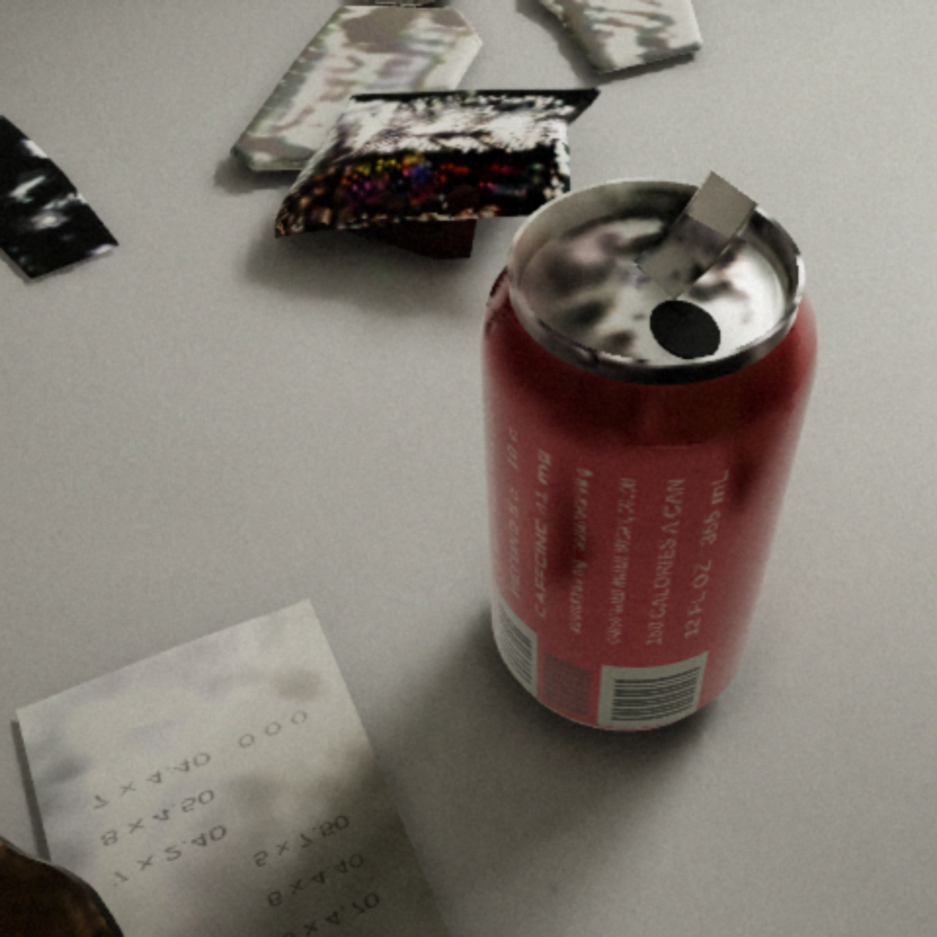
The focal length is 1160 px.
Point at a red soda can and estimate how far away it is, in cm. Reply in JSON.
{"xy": [604, 397], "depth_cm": 20.2}
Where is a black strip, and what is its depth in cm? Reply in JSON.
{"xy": [57, 221], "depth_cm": 42.6}
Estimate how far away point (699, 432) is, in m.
0.203
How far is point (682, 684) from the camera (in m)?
0.266
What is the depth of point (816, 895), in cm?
25.9
